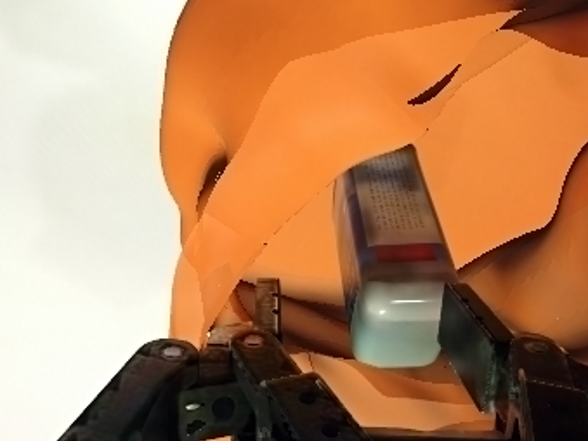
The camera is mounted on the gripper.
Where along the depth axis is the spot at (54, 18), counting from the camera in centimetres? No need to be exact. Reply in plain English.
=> 21cm.
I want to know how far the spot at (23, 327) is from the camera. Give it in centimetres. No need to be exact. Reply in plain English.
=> It's about 37cm away.
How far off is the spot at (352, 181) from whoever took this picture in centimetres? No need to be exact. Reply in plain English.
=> 24cm, roughly.
